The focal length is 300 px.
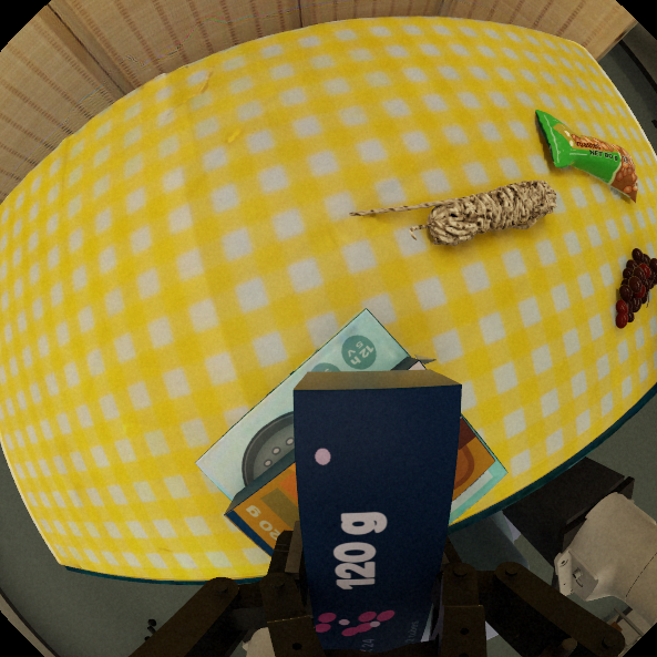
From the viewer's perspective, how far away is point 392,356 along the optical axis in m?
0.178

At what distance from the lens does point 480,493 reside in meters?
0.175

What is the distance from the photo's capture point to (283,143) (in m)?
0.280

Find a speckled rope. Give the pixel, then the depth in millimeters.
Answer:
(514, 211), 238 millimeters

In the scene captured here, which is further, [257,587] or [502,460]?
[502,460]

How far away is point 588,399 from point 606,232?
23.2cm

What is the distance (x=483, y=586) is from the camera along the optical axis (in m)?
0.066

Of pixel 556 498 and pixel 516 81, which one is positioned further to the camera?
pixel 556 498

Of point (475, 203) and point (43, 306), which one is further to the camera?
point (43, 306)

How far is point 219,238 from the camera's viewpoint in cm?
27.9

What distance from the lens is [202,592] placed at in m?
0.063

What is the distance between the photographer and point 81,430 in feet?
0.919

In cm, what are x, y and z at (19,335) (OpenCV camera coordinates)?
(-47.3, 0.8, 28.4)

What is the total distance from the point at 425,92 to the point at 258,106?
20.5 cm

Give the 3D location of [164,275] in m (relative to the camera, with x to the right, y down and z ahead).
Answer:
(-0.172, -0.056, 0.279)

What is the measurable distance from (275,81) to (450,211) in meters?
0.272

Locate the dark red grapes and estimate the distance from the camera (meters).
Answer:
[640,273], 0.232 meters

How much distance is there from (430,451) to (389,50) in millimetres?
465

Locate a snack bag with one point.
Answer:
[589, 158]

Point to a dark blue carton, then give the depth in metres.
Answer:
(362, 539), 0.079 metres

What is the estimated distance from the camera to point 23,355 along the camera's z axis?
0.929 feet
